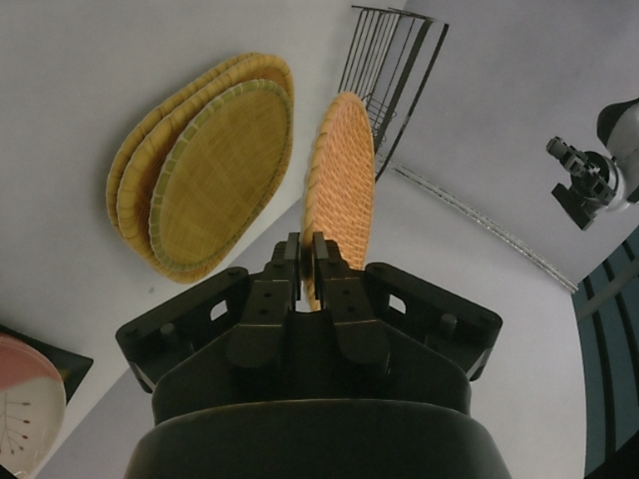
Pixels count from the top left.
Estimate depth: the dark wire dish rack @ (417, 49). 28.5cm
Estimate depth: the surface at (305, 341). 7.7cm
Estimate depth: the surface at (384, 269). 11.3cm
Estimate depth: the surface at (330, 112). 14.9cm
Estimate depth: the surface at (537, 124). 56.9cm
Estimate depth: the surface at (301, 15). 24.3cm
